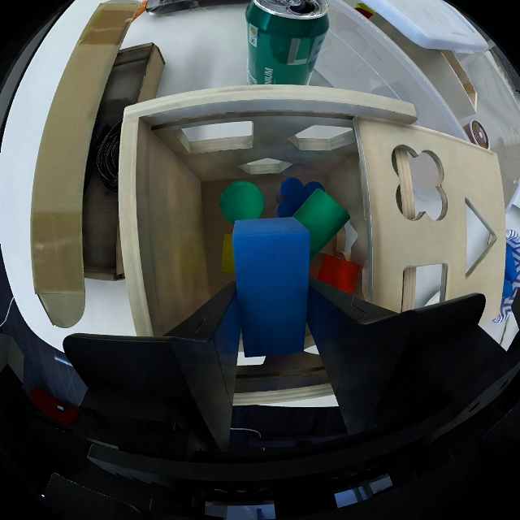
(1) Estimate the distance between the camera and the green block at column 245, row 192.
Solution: Approximately 145 mm.
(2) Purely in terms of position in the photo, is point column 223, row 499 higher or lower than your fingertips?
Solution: Lower.
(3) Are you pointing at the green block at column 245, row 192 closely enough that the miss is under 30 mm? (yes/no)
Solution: No.
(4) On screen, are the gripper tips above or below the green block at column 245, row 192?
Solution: Below.
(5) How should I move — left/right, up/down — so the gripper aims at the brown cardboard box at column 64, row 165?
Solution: 128 mm to the left, 73 mm up.
